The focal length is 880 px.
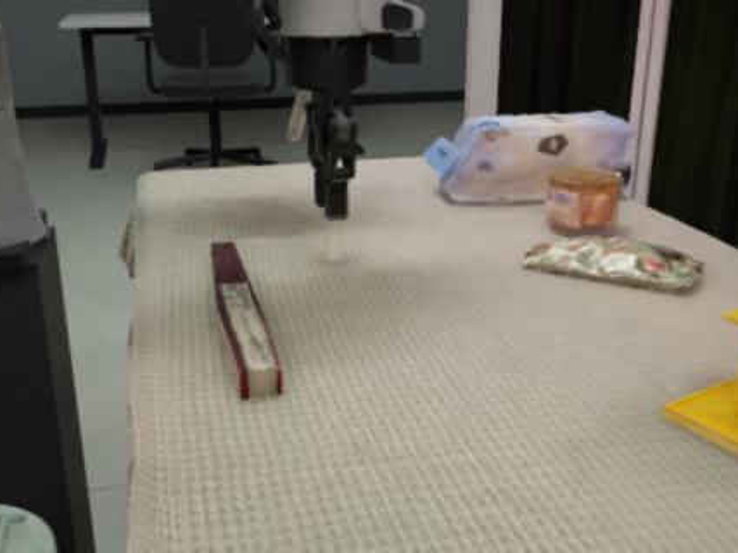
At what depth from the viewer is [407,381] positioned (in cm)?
64.1

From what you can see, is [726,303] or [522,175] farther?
[522,175]

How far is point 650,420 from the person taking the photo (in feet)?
1.924

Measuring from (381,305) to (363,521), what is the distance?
31.9 centimetres

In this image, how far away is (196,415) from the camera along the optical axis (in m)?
0.593

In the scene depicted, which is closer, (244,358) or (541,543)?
(541,543)

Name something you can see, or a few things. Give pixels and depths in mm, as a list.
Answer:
- packet [640, 256]: 840 mm
- light blue tissue pack [598, 140]: 1102 mm
- clear jar [595, 211]: 958 mm

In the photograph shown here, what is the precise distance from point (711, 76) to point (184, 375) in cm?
100.2

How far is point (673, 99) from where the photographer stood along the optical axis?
1.430 meters

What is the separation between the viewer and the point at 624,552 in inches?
17.99

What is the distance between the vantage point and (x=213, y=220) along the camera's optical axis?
40.73 inches

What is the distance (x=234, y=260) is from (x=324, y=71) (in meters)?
0.199

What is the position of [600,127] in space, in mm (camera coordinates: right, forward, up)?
(289, 1103, 187)

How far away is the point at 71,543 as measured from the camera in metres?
1.007

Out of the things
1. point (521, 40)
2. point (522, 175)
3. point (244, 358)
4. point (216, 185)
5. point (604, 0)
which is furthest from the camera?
point (521, 40)

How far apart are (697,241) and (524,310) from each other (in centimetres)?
29.7

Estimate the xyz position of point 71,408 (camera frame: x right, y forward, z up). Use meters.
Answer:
(-0.357, 1.054, -0.159)

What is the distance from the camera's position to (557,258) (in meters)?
0.867
